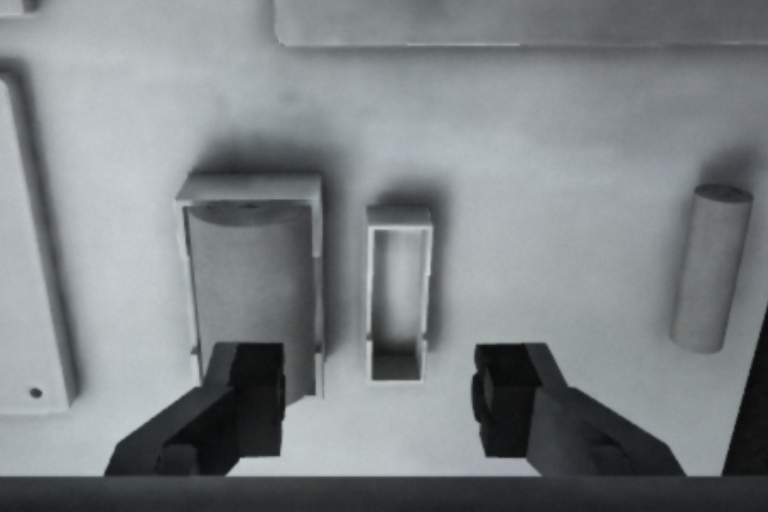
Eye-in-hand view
The span of the slim grey cylinder along its longest direction is 5.2 cm.
Looking through the camera, the slim grey cylinder is about 19.4 cm away.
